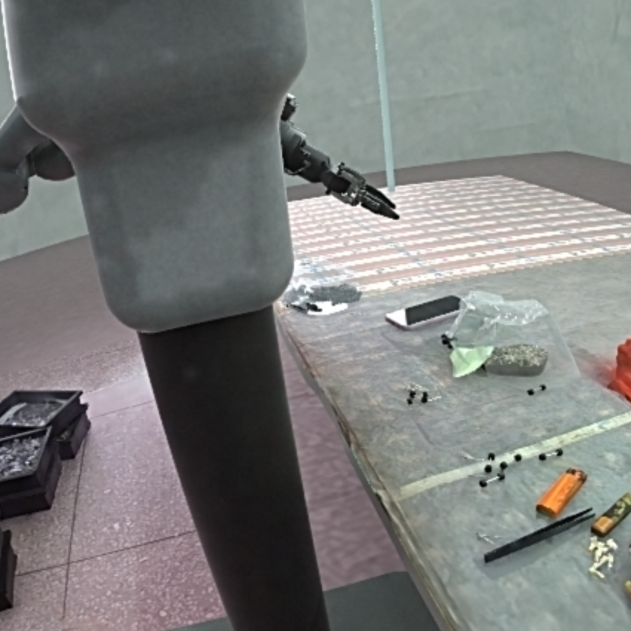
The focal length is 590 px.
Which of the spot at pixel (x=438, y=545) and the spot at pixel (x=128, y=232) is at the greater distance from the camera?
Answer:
I'd go with the spot at pixel (x=438, y=545).
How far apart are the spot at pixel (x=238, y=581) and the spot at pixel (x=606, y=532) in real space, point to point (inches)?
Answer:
Straight line: 15.5 in.
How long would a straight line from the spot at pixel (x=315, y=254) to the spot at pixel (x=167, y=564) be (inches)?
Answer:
Just about 38.3 in.
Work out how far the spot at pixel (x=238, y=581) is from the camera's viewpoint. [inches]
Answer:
Close to 23.2 in.
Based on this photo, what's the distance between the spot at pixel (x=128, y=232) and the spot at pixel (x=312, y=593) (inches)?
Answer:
Somewhere around 18.6 in.
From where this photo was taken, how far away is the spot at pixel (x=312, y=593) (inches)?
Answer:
Looks like 25.1 in.
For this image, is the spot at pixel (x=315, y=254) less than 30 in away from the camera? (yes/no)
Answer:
No.
